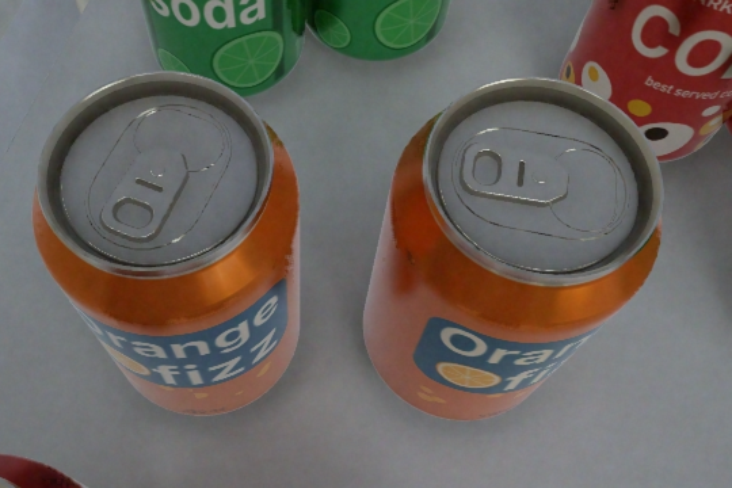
**Could you tell me whether the orange can at 502,254 would fit into a gap 6 inches wide?**
Yes

**In this picture, how far from the camera is the orange can at 502,254? A rough figure will do.**
7 inches

